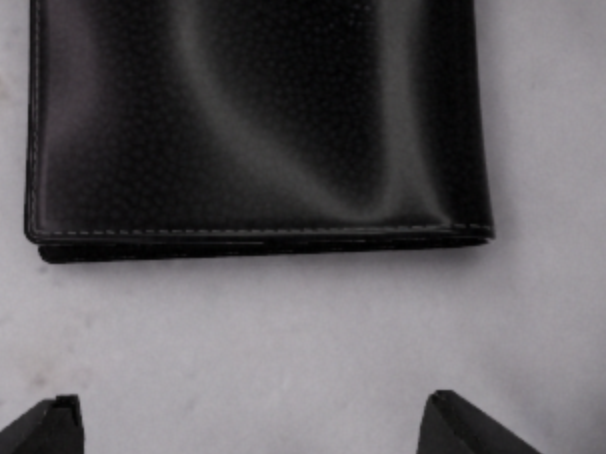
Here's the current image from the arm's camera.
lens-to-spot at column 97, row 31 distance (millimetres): 160
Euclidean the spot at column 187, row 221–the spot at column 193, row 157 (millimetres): 15
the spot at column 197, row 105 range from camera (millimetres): 157
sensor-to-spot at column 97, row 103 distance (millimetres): 157
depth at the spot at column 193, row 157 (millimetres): 155
